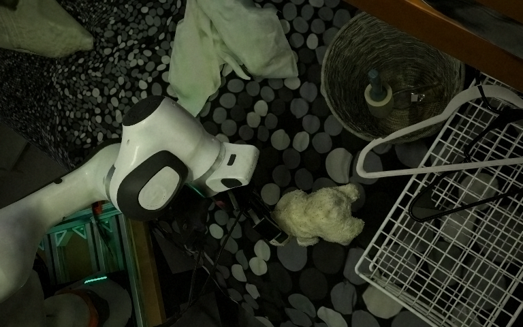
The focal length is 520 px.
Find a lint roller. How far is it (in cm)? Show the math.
Pixel: (379, 107)
Opposite edges: (365, 97), (391, 88)
Apparent size = √((391 − 365)² + (97 − 88)²) = 28 px
True size ≈ 6.2 cm
Distance = focal length × true size ÷ apparent size = 520 × 6.2 ÷ 28 = 115.1 cm
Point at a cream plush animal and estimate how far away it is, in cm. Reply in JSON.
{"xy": [311, 208], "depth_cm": 89.4}
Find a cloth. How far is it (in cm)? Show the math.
Pixel: (235, 41)
Opposite edges: (169, 66), (280, 23)
Apparent size = √((280 − 169)² + (66 − 23)²) = 119 px
True size ≈ 31.3 cm
Distance = focal length × true size ÷ apparent size = 520 × 31.3 ÷ 119 = 136.8 cm
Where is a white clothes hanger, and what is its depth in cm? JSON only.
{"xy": [507, 95], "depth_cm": 86.7}
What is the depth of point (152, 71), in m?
1.438
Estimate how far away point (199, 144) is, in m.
0.771
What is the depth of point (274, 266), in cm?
131.4
